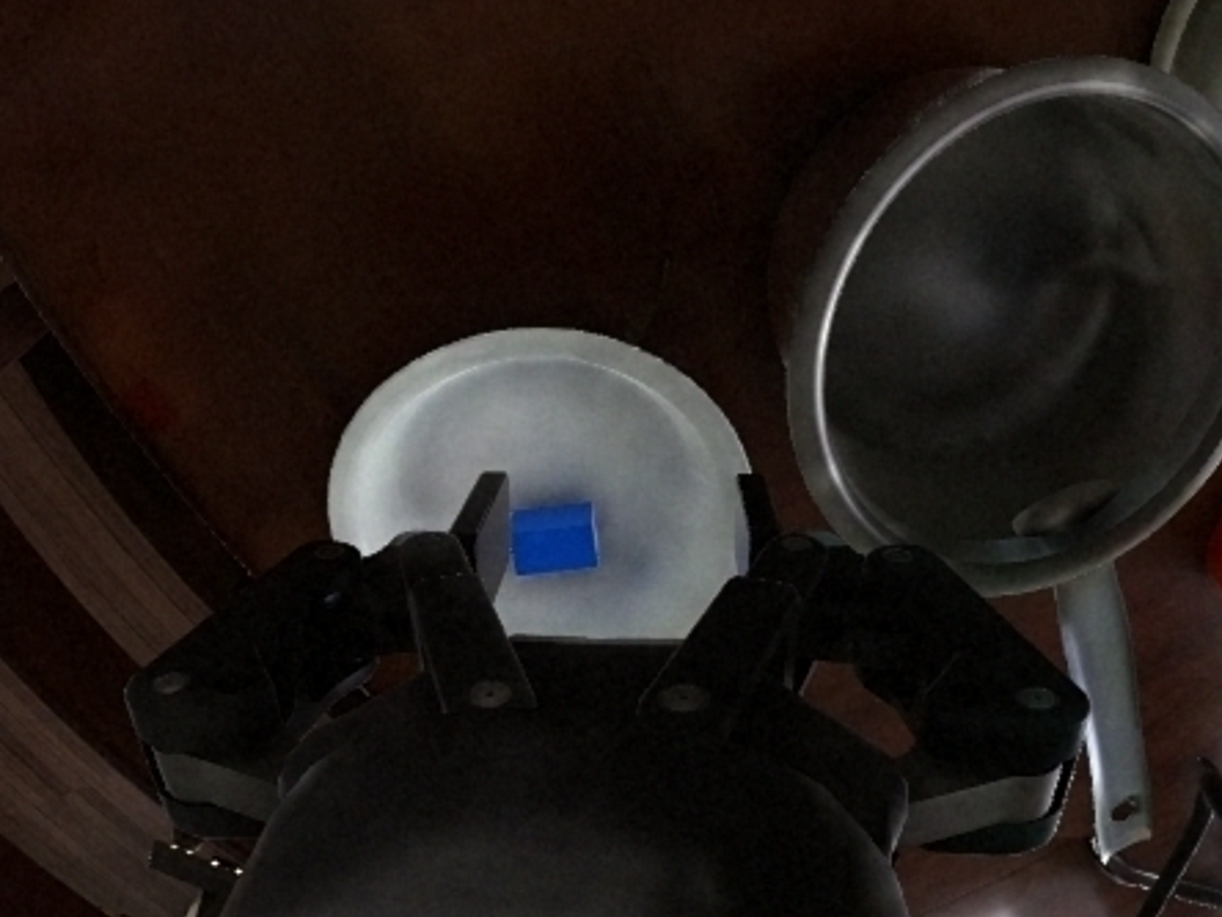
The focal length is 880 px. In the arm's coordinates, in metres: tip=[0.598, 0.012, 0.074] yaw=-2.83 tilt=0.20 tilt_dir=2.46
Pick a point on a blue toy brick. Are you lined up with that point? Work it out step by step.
Blue toy brick: at (532, 554)
Going straight down, the gripper lands at: (608, 373)
Offset right in the picture: about -0.028 m
Offset up in the picture: about -0.057 m
Picture right, in the arm's axes = (cos(yaw), sin(yaw)) = (cos(-2.83), sin(-2.83)) = (-0.952, -0.307)
Picture up, in the arm's axes = (-sin(yaw), cos(yaw)) = (0.307, -0.952)
Move = offset right * picture right + offset up * picture up = -0.028 * (-0.952, -0.307) + (-0.057) * (0.307, -0.952) = (0.009, 0.063) m
New position = tip + move = (0.598, 0.012) + (0.009, 0.063) = (0.607, 0.075) m
Distance to move = sqrt(0.009^2 + 0.063^2) = 0.064 m
Lined up (within 0.02 m)? 0.064 >= 0.02, so no
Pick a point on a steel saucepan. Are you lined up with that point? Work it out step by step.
Steel saucepan: at (989, 227)
Going straight down, the gripper lands at: (608, 373)
Offset right in the picture: about 0.128 m
Offset up in the picture: about 0.044 m
Picture right, in the arm's axes = (cos(yaw), sin(yaw)) = (cos(-2.83), sin(-2.83)) = (-0.952, -0.307)
Picture up, in the arm's axes = (-sin(yaw), cos(yaw)) = (0.307, -0.952)
Move = offset right * picture right + offset up * picture up = 0.128 * (-0.952, -0.307) + 0.044 * (0.307, -0.952) = (-0.108, -0.081) m
New position = tip + move = (0.598, 0.012) + (-0.108, -0.081) = (0.490, -0.069) m
Distance to move = sqrt((-0.108)^2 + (-0.081)^2) = 0.135 m
Lined up (within 0.02 m)? 0.135 >= 0.02, so no
